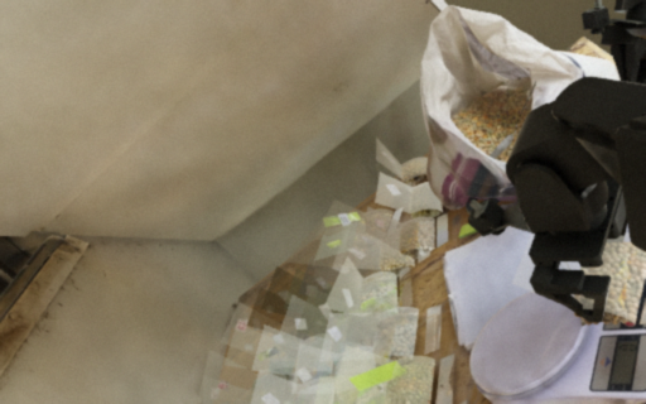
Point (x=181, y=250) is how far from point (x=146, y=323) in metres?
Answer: 0.305
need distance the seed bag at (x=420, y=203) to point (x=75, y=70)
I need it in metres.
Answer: 0.612
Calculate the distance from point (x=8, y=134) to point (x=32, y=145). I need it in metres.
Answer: 0.059
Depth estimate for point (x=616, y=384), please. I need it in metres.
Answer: 0.706
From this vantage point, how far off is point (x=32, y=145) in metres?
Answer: 1.150
